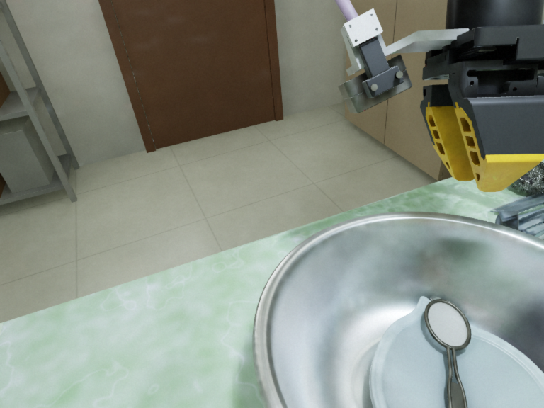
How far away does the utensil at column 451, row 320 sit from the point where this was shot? 31.1 centimetres from the camera.
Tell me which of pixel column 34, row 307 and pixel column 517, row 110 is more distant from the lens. It's pixel column 34, row 307.
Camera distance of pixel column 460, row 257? That's 33.6 centimetres.
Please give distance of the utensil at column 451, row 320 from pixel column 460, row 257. Around 5.7 centimetres.
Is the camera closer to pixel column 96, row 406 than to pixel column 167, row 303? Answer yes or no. Yes
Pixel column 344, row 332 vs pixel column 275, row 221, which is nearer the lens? Going with pixel column 344, row 332.
